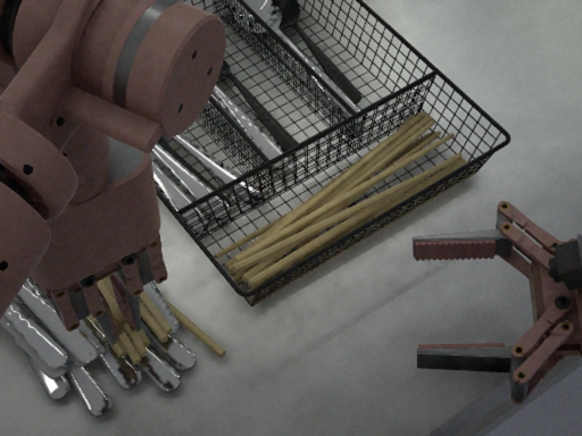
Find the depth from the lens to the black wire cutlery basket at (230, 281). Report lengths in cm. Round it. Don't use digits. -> Eighty centimetres.
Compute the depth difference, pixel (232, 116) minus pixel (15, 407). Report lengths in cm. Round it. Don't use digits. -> Fifteen centimetres.
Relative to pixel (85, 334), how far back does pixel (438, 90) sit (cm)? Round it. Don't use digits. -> Seventeen centimetres.
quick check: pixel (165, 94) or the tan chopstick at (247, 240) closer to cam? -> Pixel (165, 94).
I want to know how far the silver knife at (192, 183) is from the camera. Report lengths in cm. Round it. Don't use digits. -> Ninety centimetres.
